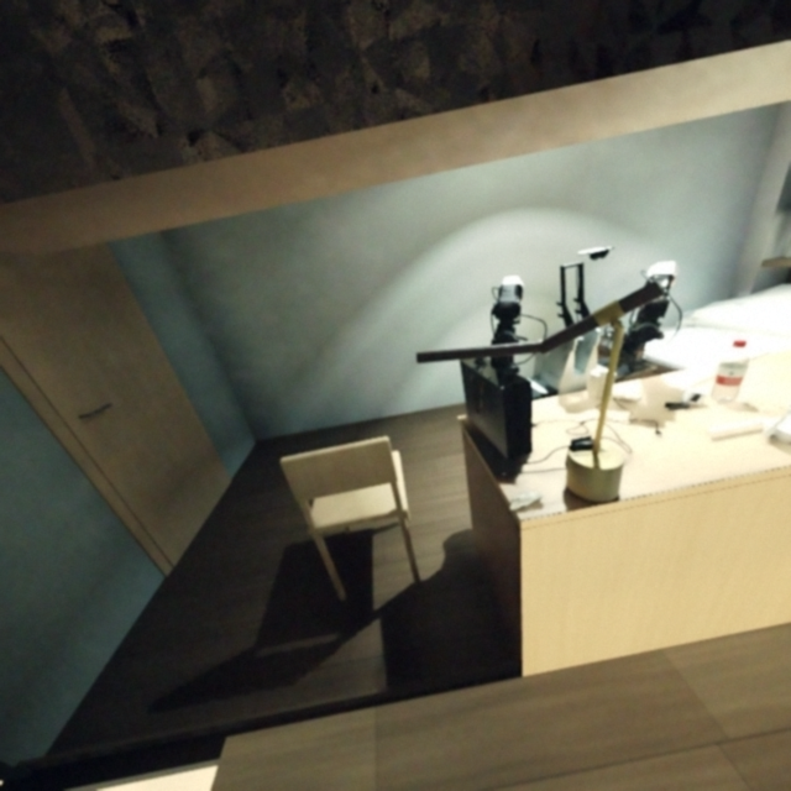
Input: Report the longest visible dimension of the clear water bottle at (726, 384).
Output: 0.184 m
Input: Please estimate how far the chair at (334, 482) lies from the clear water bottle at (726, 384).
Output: 1.367 m
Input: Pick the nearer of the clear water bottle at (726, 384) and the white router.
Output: the white router
